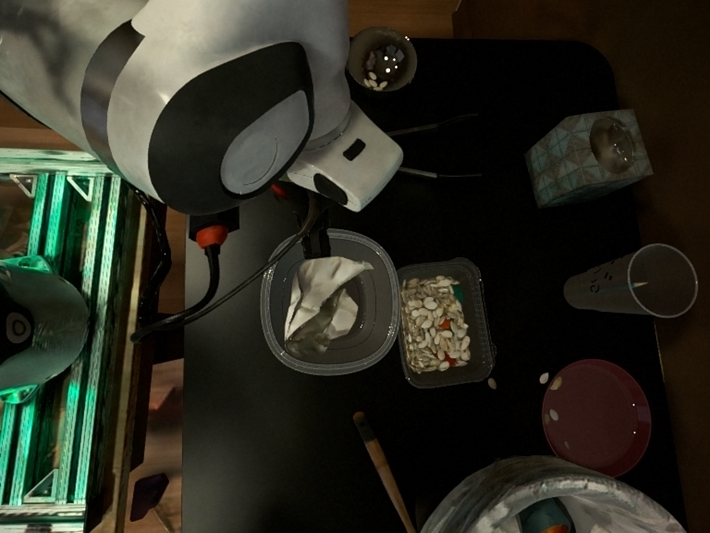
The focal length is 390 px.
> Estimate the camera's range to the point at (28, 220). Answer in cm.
roughly 57.8 cm
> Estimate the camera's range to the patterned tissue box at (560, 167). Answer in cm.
roughly 62.1 cm
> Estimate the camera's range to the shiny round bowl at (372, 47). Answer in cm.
roughly 70.2 cm
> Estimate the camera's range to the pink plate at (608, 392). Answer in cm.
roughly 66.3 cm
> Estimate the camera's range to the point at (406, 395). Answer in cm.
roughly 63.8 cm
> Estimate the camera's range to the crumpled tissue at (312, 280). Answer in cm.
roughly 52.1 cm
